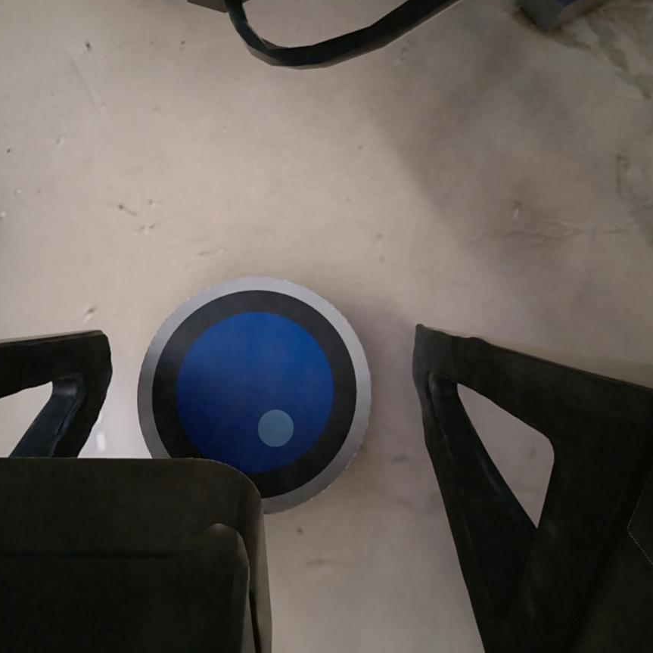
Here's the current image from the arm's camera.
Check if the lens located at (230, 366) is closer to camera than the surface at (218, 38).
yes

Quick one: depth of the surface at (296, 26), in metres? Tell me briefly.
The camera sees the surface at (296, 26) at a depth of 0.160 m.

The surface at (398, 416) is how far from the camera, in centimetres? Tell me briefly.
The estimated depth of the surface at (398, 416) from the camera is 13.9 cm.

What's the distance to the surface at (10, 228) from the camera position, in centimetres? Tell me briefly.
Measured from the camera, the surface at (10, 228) is 14.2 cm away.

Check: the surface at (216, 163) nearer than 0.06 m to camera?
no

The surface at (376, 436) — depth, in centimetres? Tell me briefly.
The estimated depth of the surface at (376, 436) from the camera is 13.8 cm.

